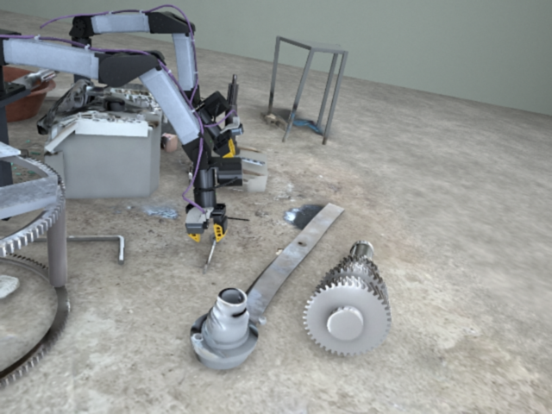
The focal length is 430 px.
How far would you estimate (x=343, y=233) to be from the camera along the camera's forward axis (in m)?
1.371

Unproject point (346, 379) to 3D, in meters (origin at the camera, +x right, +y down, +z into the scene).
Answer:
(0.138, 0.340, 0.838)

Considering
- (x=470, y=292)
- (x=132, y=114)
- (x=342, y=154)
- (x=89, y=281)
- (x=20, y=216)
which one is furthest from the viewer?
(x=342, y=154)

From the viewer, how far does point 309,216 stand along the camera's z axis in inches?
56.21

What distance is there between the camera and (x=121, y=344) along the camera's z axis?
812 mm

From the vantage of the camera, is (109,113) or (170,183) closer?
(109,113)

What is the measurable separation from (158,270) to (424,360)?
0.642 metres

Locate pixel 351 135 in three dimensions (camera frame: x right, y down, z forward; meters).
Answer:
(0.427, -0.402, 2.411)

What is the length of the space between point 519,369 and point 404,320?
263 mm

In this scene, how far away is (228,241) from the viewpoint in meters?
1.200

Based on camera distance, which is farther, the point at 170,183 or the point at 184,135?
the point at 170,183

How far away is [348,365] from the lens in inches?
34.38

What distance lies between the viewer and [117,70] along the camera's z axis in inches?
35.88

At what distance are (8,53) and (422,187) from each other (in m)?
1.576

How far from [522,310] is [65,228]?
3.819ft

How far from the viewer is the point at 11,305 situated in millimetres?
846

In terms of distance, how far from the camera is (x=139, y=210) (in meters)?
1.257
